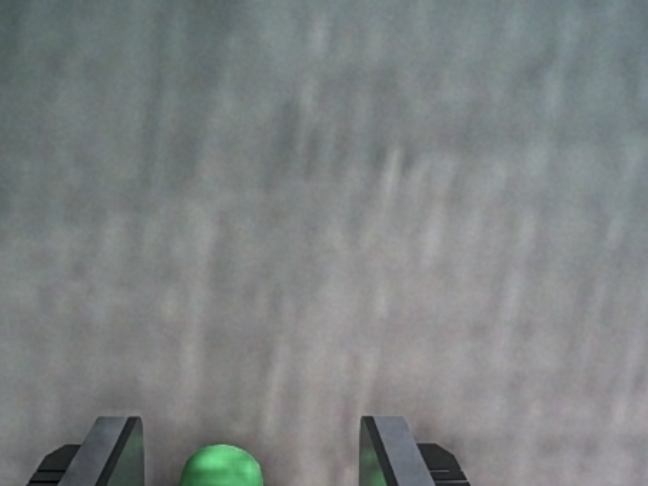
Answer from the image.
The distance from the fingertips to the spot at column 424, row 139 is 6.4 cm.
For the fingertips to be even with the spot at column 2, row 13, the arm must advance 1.6 cm.
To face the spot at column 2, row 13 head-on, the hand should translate 4.0 cm left and 7.6 cm up.
